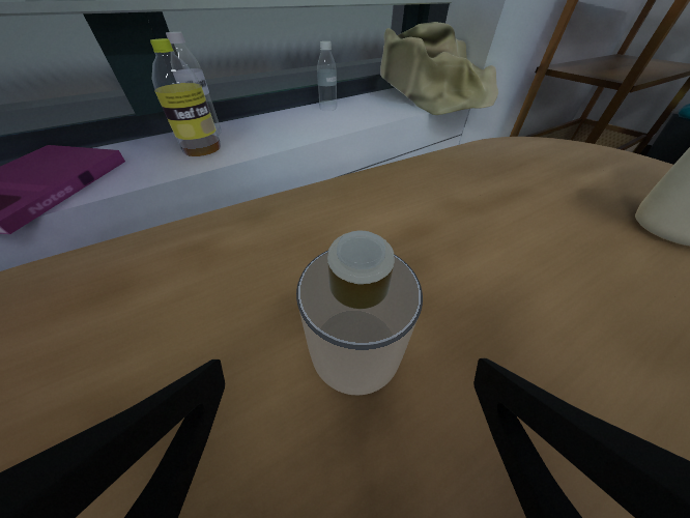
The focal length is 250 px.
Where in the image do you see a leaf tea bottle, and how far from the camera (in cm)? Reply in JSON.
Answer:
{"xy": [185, 105], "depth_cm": 47.1}

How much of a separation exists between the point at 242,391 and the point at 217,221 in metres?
0.203

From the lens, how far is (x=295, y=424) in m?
0.162

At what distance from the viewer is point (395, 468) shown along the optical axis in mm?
148

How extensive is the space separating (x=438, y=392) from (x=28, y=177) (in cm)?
72.0

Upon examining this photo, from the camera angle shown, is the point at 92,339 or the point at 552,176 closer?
the point at 92,339

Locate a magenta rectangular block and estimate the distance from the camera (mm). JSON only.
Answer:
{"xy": [47, 177], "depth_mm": 436}

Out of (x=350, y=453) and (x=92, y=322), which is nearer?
(x=350, y=453)

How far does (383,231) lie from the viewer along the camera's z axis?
28.6cm

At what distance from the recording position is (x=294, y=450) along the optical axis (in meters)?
0.153

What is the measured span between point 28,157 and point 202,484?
72.7cm

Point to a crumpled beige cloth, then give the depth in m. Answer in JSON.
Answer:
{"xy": [429, 61], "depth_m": 0.700}

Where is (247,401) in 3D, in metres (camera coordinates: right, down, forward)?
(-0.064, 0.092, 0.170)

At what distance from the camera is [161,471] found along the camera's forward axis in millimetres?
78

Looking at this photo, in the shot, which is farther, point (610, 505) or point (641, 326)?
point (641, 326)

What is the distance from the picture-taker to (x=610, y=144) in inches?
49.84

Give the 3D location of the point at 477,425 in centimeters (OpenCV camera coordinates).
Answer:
(8.0, 10.0, 16.2)

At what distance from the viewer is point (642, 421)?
16.4 cm

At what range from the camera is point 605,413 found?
167 mm

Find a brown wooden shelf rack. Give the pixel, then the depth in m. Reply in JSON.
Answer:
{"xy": [645, 74], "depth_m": 0.840}

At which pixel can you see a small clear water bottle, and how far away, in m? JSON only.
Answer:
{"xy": [327, 101], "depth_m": 0.746}

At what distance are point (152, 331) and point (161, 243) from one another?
0.367 feet
